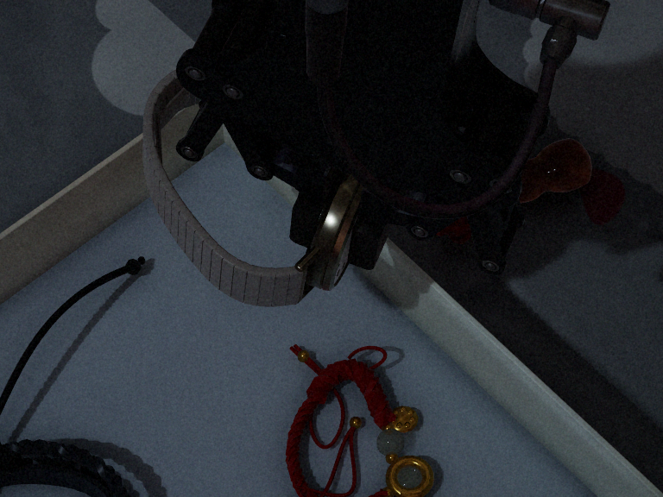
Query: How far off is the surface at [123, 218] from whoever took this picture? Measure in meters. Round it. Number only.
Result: 0.62
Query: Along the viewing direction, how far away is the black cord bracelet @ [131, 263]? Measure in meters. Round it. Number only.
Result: 0.60
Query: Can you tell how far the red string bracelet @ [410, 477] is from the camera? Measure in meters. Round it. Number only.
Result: 0.56
